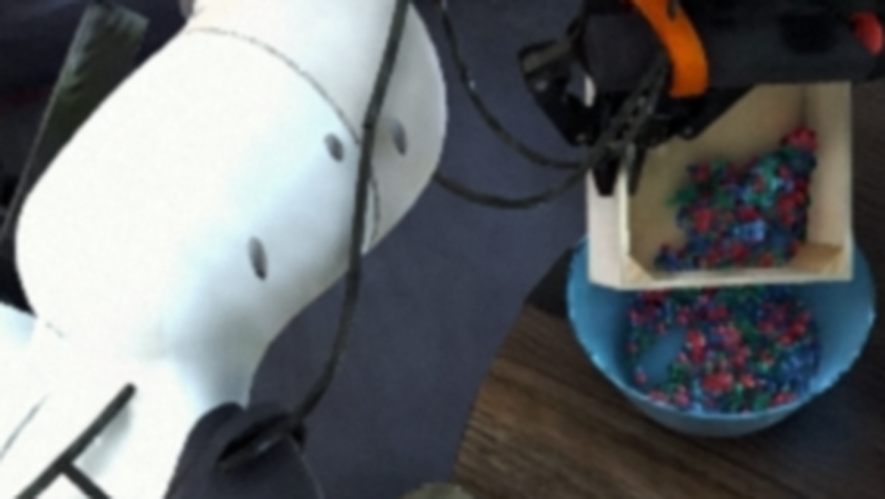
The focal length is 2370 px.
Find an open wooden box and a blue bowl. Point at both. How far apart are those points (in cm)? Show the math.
Open wooden box: pixel (768, 113), depth ≈ 134.5 cm
Blue bowl: pixel (587, 300), depth ≈ 141.0 cm
Offset across the image ≈ 14.1 cm
Depth offset = 141.0 - 134.5 = 6.5 cm
Distance = √(offset across the image² + depth offset²) = √(14.1² + 6.5²) = 15.5 cm
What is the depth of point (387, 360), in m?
2.26
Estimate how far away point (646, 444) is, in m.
1.40
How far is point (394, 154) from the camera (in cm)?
87.6
